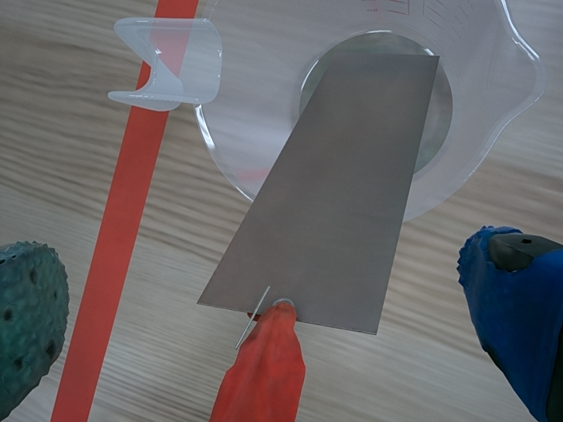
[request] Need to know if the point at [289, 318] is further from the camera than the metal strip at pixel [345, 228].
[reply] no
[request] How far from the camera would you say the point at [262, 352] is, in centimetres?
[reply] The camera is 13.1 centimetres from the point at [262, 352].
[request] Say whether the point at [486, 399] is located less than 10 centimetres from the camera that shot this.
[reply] no
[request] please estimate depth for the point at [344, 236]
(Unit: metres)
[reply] 0.159 metres, roughly.
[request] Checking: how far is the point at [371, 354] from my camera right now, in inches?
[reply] It's roughly 10.2 inches from the lens.
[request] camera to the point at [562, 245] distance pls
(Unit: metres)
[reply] Roughly 0.095 metres from the viewpoint.
